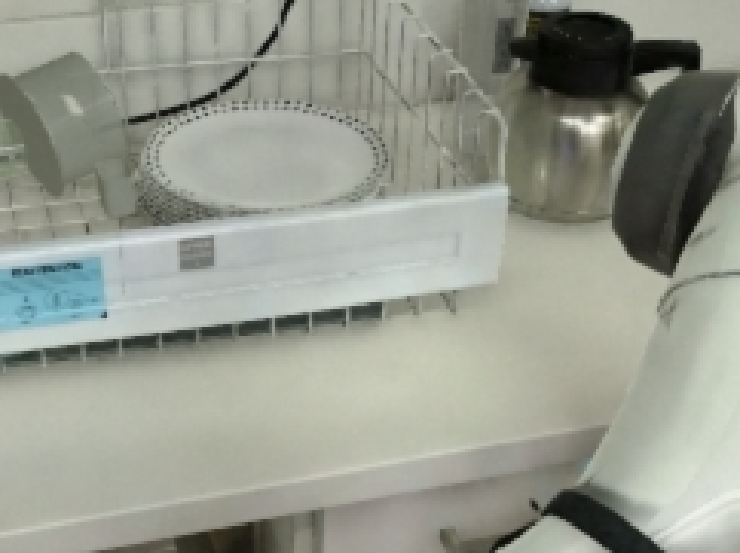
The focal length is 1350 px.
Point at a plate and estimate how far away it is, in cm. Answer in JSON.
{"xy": [304, 154], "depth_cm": 144.3}
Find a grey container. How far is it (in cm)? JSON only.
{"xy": [111, 203], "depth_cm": 139.1}
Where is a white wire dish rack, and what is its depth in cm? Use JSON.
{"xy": [191, 264], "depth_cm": 115.1}
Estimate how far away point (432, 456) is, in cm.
111.6
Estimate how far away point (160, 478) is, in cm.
109.4
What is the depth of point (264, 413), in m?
1.158
